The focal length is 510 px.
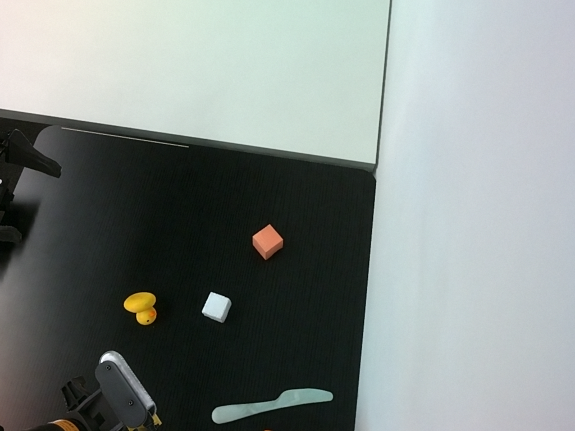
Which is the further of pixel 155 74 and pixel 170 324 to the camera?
pixel 155 74

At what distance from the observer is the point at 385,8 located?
3.463ft

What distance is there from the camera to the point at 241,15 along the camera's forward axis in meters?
1.031

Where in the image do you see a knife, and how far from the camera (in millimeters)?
(217, 413), 717 millimeters

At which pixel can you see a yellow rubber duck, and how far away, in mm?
[144,316], 751 mm

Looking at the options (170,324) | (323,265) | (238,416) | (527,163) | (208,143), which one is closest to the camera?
(527,163)

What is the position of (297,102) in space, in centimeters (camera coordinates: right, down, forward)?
(1.9, -20.8, 94.6)

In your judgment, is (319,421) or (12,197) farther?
(12,197)

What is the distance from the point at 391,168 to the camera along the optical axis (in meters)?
0.759

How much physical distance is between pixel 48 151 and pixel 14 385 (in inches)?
15.31

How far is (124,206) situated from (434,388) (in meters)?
0.617

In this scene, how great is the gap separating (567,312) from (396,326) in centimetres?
34.4

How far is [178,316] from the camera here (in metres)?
0.780

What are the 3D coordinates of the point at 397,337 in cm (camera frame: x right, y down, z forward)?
(11.8, 13.1, 54.9)

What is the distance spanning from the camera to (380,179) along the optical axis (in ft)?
2.786

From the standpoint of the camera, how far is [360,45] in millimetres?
1011

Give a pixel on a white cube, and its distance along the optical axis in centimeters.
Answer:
[216, 305], 76.2 centimeters

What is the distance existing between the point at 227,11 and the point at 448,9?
1.973 ft

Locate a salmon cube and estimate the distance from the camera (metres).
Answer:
(266, 247), 0.795 metres

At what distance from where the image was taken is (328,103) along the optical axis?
3.111 ft

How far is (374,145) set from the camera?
3.000 ft
